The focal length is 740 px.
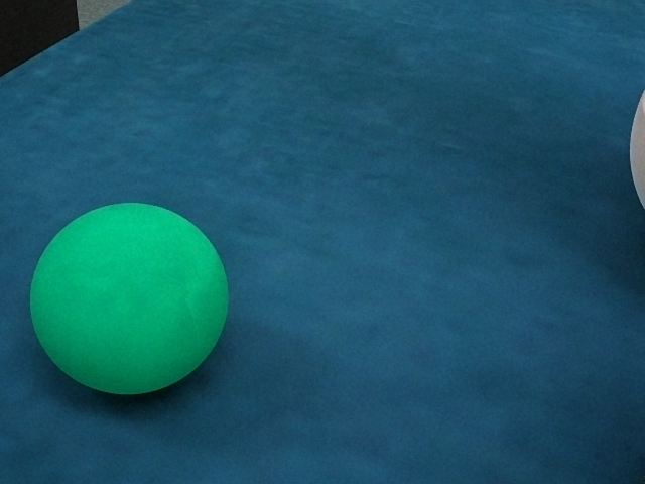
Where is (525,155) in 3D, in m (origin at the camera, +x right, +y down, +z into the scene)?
(0.097, -0.041, 0.354)

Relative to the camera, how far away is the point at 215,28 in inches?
16.97

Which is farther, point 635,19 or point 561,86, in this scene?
point 635,19

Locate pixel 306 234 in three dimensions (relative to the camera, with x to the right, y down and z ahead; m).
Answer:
(-0.006, -0.003, 0.289)

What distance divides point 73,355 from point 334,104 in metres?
0.220

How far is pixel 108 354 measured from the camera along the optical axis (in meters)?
0.189

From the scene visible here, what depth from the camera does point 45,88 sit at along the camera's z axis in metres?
0.356

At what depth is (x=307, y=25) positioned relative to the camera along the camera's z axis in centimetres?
44.9

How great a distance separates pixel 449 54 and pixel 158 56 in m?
0.169

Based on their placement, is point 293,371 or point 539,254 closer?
point 293,371

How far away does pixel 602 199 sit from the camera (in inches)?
13.02

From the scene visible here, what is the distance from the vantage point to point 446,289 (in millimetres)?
272

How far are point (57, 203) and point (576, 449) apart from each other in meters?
0.206

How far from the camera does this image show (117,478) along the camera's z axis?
0.648 ft

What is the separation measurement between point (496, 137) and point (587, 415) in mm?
170

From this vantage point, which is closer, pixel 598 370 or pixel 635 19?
pixel 598 370

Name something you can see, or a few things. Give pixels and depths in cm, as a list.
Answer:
- green ball (128,284): 18.7 cm

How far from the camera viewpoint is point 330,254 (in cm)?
28.0
